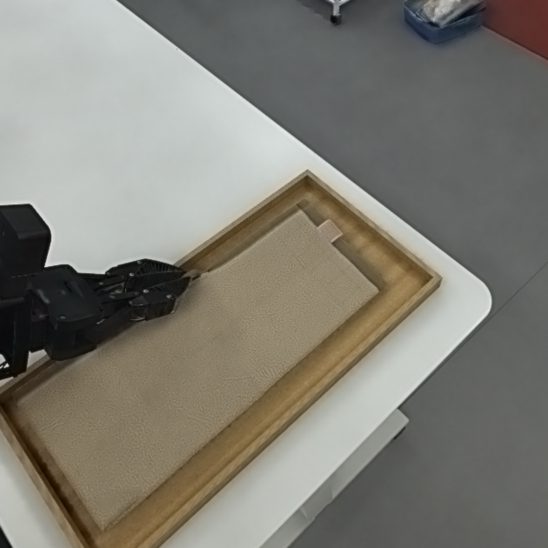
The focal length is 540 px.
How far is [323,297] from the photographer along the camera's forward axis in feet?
2.235

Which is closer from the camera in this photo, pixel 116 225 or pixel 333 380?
pixel 333 380

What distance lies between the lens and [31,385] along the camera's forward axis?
61.4 centimetres

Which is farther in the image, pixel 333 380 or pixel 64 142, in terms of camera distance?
pixel 64 142

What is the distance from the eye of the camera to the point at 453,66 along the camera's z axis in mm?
2110

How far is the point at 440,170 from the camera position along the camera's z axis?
1.828 m

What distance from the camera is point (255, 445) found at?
0.601 metres

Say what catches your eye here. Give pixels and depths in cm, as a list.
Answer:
- tan towel (82, 415): 61.0 cm
- blue bin (417, 23): 219.4 cm
- container (444, 23): 216.9 cm

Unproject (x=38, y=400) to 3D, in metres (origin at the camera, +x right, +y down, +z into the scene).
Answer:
(-0.245, 0.132, 0.611)

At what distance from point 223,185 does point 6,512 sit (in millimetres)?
486

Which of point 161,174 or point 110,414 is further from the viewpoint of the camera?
point 161,174

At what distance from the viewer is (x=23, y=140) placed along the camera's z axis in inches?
36.41

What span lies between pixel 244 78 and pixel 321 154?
52.4 centimetres

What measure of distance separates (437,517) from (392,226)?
850mm

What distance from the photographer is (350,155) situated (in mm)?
1908

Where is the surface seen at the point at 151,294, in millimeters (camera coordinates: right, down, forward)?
(-131, 21, 615)

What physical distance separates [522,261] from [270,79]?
1.212 metres

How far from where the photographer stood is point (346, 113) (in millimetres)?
2023
